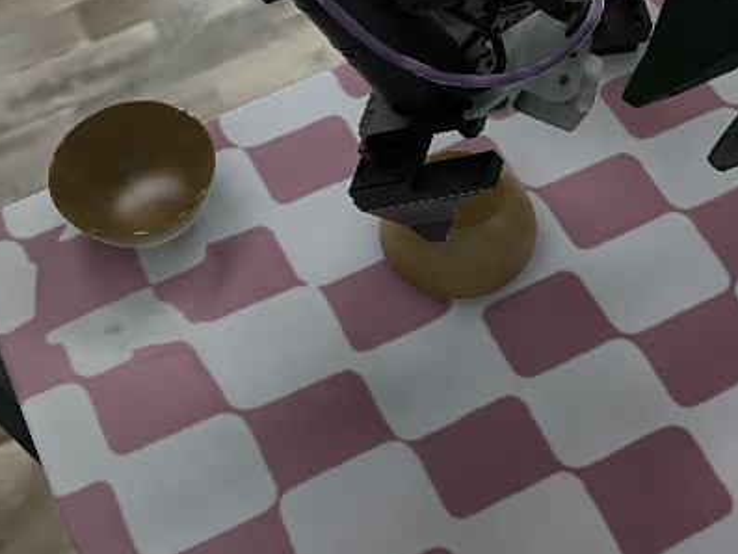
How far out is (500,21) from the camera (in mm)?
653

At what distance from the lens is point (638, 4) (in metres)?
0.86

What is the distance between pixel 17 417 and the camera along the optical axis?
1377 millimetres

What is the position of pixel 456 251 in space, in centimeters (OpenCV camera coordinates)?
(6.1, -1.7, 74.6)

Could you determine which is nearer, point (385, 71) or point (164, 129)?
point (385, 71)

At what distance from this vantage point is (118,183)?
2.754ft

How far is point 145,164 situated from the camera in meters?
0.84

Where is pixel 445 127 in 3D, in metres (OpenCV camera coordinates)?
(0.045, -0.088, 0.629)

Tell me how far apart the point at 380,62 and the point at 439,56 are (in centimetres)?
3.6

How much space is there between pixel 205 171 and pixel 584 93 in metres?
0.33

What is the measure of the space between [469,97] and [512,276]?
7.34 inches

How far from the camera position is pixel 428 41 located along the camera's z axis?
0.61 meters

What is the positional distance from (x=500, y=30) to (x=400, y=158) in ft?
0.32

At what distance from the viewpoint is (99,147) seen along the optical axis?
0.83m

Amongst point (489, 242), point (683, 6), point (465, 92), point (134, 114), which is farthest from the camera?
point (134, 114)

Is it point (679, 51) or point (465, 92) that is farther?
point (465, 92)

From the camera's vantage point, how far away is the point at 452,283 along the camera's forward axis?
0.76m
